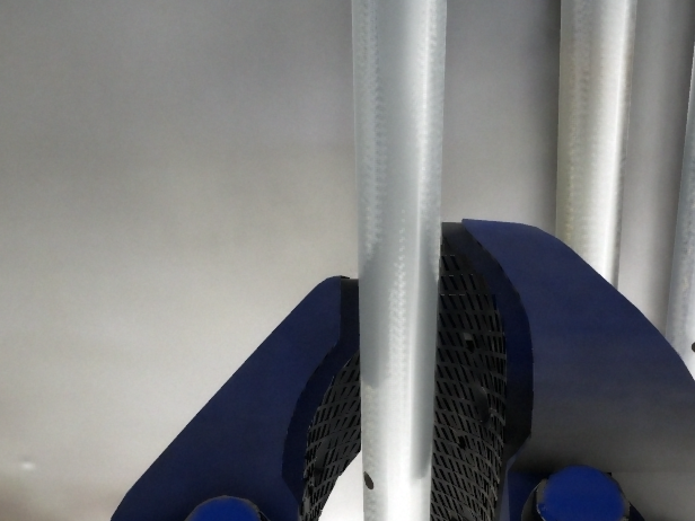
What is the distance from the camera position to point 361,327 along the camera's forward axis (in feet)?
0.420

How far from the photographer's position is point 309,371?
0.108 m

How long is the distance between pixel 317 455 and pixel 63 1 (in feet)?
0.286

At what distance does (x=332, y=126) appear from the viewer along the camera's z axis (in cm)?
15.7

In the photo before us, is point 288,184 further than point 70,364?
No

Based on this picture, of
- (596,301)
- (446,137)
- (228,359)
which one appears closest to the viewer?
(596,301)

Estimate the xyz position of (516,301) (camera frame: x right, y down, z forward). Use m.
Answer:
(0.017, 0.004, 0.090)

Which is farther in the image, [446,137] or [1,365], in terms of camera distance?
[1,365]

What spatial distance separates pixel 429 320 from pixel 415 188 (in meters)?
0.022

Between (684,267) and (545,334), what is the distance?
0.266ft

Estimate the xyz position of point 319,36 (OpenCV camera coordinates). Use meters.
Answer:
(-0.005, -0.037, 0.149)

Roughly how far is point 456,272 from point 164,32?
0.078m

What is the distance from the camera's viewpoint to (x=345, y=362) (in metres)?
0.109

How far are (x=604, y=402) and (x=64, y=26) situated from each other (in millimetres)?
110

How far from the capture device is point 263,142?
0.523 ft

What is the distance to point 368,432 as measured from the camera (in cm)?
13.7

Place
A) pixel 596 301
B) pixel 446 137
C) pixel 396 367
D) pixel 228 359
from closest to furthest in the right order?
pixel 596 301, pixel 396 367, pixel 446 137, pixel 228 359

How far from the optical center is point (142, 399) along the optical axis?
19.1 centimetres

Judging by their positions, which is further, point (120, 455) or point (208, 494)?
point (120, 455)

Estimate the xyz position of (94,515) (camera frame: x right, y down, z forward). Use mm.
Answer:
(-58, 59, 209)

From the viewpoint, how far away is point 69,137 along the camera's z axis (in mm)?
161

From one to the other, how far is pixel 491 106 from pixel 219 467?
83mm

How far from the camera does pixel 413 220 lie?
0.377ft
